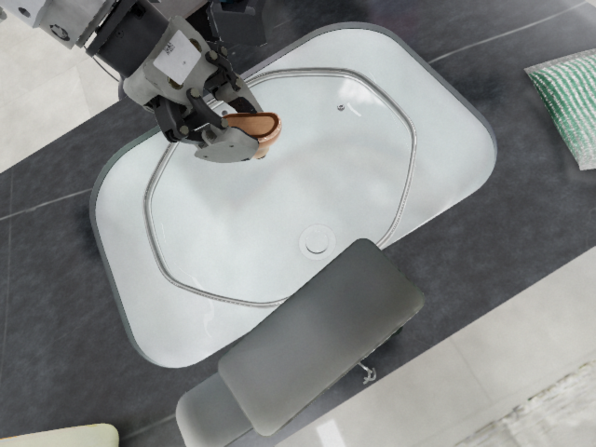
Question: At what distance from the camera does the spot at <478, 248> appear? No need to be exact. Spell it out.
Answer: thirty-four centimetres

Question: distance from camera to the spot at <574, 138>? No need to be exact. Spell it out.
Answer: thirty-four centimetres

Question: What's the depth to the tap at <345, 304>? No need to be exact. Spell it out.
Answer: seventeen centimetres

